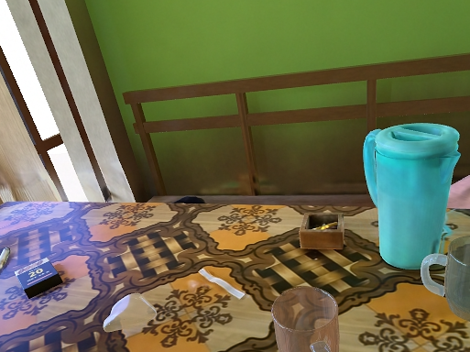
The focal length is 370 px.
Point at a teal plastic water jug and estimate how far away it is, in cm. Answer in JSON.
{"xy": [390, 188], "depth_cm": 54.0}
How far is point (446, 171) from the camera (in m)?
0.502
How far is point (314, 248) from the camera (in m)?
0.687
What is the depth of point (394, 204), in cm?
54.9
